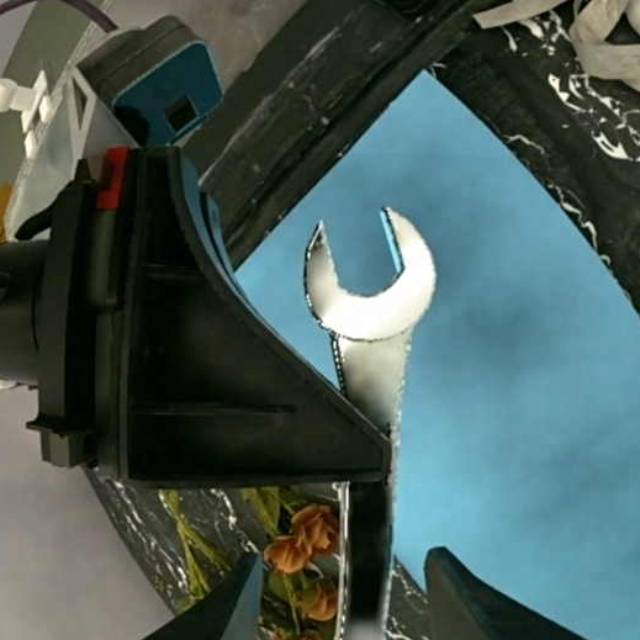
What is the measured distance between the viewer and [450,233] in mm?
252

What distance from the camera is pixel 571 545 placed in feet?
0.735

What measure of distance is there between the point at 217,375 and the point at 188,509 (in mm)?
415

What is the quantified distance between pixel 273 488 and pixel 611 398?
290 millimetres

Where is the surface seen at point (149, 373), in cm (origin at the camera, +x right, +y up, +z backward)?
(-5.1, -1.6, -11.0)

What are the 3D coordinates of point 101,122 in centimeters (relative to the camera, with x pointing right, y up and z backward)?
(-7.2, 6.4, -10.5)

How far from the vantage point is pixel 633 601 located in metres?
0.194

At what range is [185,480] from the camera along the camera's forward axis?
0.326ft

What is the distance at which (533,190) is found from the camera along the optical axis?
22.1 cm

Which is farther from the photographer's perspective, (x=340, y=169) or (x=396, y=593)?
(x=396, y=593)

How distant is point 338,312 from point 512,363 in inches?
6.76

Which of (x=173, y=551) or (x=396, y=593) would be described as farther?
(x=173, y=551)

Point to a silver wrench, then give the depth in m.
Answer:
(368, 326), 0.124 m

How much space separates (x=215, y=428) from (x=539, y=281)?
21.4cm

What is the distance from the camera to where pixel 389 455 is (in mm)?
117

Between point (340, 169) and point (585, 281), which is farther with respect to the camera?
point (340, 169)

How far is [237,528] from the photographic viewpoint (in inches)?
15.72

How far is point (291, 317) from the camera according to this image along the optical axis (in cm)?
32.2
